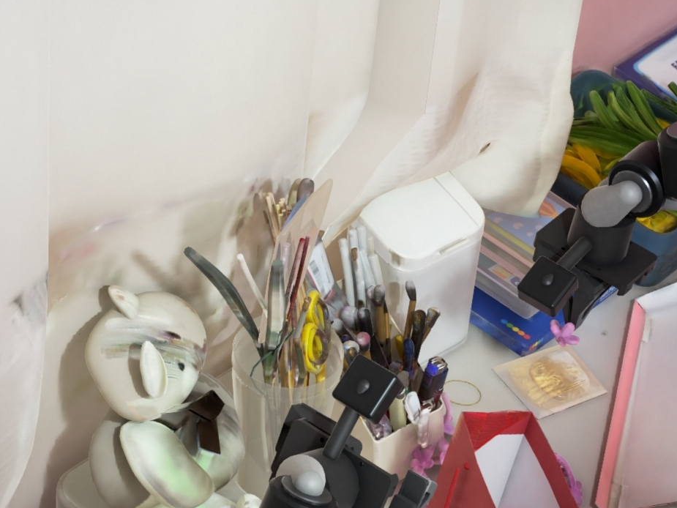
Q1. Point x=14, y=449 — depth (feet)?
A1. 7.7

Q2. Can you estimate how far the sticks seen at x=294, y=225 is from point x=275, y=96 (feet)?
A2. 0.4

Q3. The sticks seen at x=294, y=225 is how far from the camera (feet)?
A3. 7.6

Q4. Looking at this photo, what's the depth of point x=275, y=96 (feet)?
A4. 7.7

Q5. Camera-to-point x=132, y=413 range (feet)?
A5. 7.8

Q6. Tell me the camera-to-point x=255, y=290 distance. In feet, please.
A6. 7.5

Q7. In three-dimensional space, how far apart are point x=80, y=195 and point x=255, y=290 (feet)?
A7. 0.6

